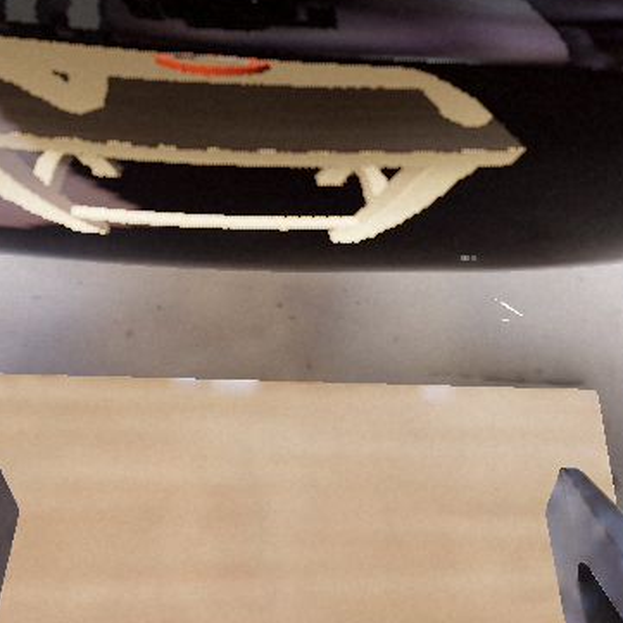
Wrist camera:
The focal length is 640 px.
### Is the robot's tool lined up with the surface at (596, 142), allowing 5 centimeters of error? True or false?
False

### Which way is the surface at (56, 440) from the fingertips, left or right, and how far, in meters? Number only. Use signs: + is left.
0.107

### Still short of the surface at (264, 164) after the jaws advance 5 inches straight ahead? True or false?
True

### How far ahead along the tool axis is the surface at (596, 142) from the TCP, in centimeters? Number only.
17.5

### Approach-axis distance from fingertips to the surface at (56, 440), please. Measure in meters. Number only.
0.110

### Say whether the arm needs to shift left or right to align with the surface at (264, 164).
left

